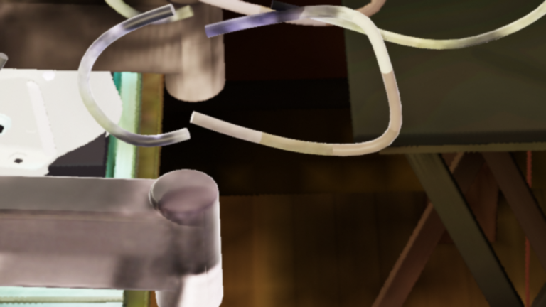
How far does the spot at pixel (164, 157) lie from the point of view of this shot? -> Roughly 45.5 in
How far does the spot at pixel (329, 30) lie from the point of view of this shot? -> Roughly 43.6 in
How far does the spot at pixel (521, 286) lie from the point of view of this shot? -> Roughly 47.9 in
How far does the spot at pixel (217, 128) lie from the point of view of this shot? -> Roughly 42.3 in
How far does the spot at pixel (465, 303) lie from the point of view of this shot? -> Roughly 48.2 in
